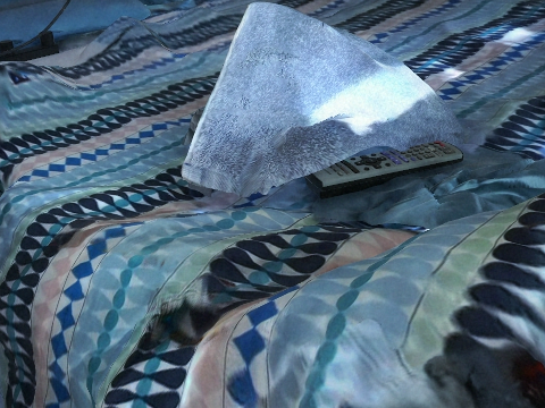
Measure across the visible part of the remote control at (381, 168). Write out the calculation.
True span ≈ 19.6 cm
Opposite edges: (306, 185), (462, 150)
Span in the image = √((462 - 306)² + (185 - 150)²) = 160 px
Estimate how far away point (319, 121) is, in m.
0.79
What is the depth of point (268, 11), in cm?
77.9
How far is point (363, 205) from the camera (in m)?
0.73
